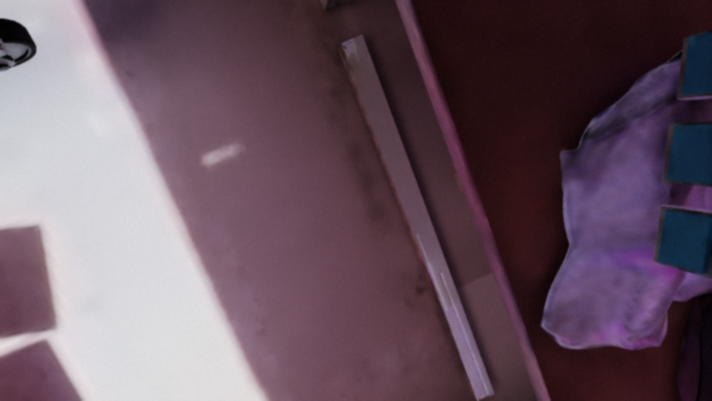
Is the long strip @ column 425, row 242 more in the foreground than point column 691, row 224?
No
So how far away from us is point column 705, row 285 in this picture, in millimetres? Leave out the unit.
239
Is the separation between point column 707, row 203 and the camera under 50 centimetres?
Yes
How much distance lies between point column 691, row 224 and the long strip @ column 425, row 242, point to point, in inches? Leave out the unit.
34.4
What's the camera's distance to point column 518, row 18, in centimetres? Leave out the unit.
21.0
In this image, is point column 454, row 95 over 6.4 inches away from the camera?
Yes
